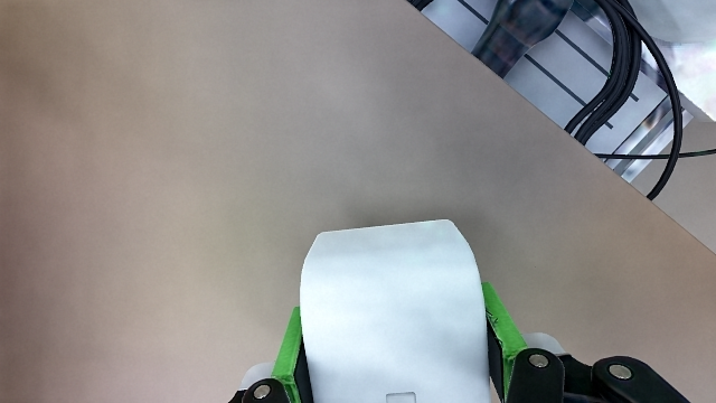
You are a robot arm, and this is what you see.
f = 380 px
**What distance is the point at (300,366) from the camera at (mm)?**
The point at (300,366) sits about 124 mm away.

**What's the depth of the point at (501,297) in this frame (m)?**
Maybe 0.238 m.

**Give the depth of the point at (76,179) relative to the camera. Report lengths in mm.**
The camera is 237 mm from the point at (76,179).

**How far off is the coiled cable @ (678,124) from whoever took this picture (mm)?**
About 252 mm.

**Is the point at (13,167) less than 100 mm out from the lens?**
no

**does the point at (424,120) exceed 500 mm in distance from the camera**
no

